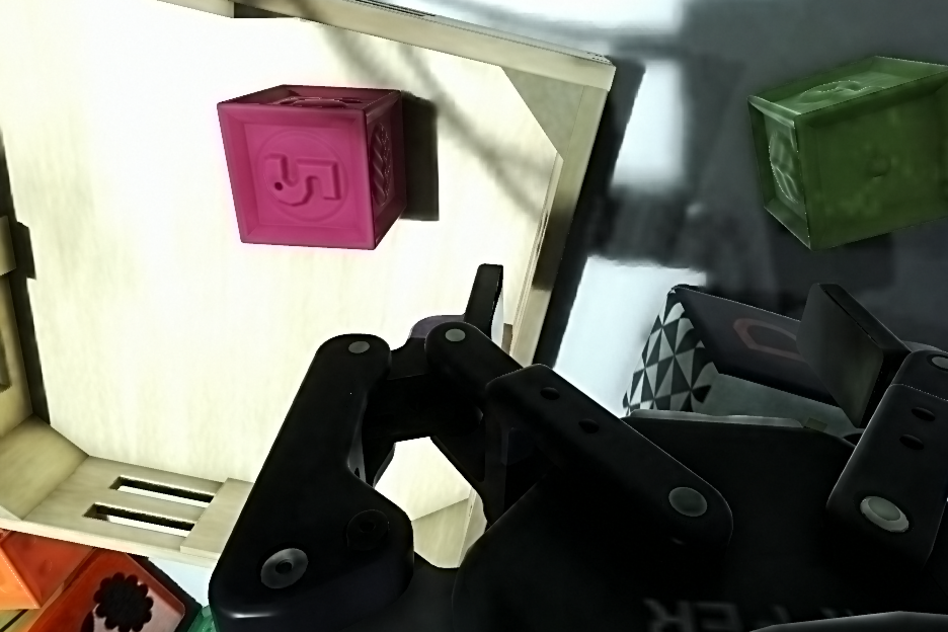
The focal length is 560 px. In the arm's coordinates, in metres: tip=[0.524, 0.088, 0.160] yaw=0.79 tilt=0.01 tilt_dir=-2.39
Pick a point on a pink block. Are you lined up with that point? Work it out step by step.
Pink block: pixel (346, 143)
Spot straight below the gripper: (612, 190)
Gap right in the image ≈ -0.106 m
Gap up in the image ≈ 0.027 m
Image right, in the arm's axes = (cos(yaw), sin(yaw)) = (cos(0.79), sin(0.79)) = (0.704, 0.710)
Image up, in the arm's axes = (-sin(yaw), cos(yaw)) = (-0.710, 0.704)
Move = gap right × image right + gap up × image up = -0.106 × (0.704, 0.710) + 0.027 × (-0.710, 0.704) = (-0.094, -0.056) m
New position = tip + move = (0.524, 0.088) + (-0.094, -0.056) = (0.430, 0.032) m
Length of the move = √((-0.094)² + (-0.056)²) = 0.109 m
Lined up (within 0.02 m)? 0.109 ≥ 0.02, so no
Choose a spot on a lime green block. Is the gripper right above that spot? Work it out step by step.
Lime green block: pixel (842, 174)
Spot straight below the gripper: (612, 190)
Gap right in the image ≈ 0.076 m
Gap up in the image ≈ 0.026 m
Image right, in the arm's axes = (cos(yaw), sin(yaw)) = (cos(0.79), sin(0.79)) = (0.704, 0.710)
Image up, in the arm's axes = (-sin(yaw), cos(yaw)) = (-0.710, 0.704)
Move = gap right × image right + gap up × image up = 0.076 × (0.704, 0.710) + 0.026 × (-0.710, 0.704) = (0.035, 0.072) m
New position = tip + move = (0.524, 0.088) + (0.035, 0.072) = (0.559, 0.160) m
Length of the move = √(0.035² + 0.072²) = 0.080 m
Lined up (within 0.02 m)? 0.080 ≥ 0.02, so no
